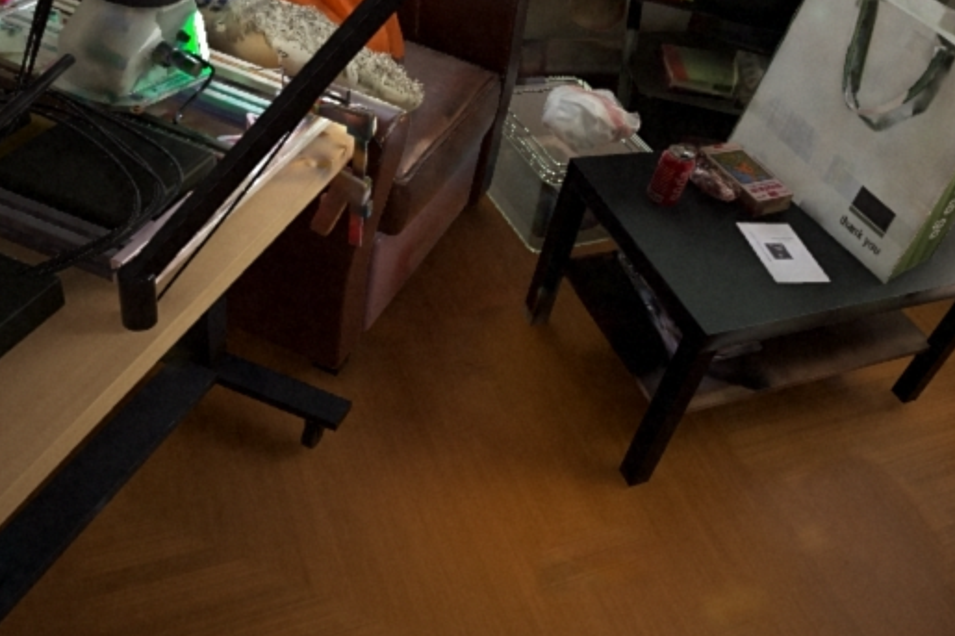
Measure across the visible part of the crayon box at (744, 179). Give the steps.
True size ≈ 21.9 cm
Endpoints: (706, 146), (780, 211)
Apparent size = √((780 - 706)² + (211 - 146)²) = 98 px
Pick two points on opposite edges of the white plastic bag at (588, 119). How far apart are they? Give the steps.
True size ≈ 21.5 cm
Endpoints: (552, 90), (616, 142)
Apparent size = √((616 - 552)² + (142 - 90)²) = 82 px
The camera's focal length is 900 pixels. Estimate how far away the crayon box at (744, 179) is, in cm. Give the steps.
Depth = focal length × true size / apparent size = 900 × 21.9 / 98 = 201.1 cm
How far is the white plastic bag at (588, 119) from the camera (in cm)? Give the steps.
Depth = focal length × true size / apparent size = 900 × 21.5 / 82 = 236.0 cm
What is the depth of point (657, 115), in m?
2.989
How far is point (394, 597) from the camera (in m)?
1.596
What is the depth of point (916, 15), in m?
1.920
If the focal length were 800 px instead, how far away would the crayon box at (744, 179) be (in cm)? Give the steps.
Depth = focal length × true size / apparent size = 800 × 21.9 / 98 = 178.8 cm
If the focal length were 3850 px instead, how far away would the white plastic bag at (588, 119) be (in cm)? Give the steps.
Depth = focal length × true size / apparent size = 3850 × 21.5 / 82 = 1009.5 cm
